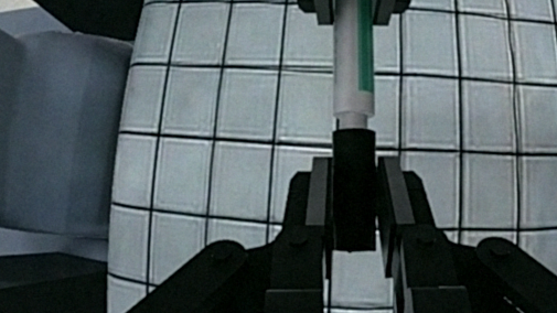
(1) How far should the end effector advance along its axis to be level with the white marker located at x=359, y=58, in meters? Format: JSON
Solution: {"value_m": 0.029}
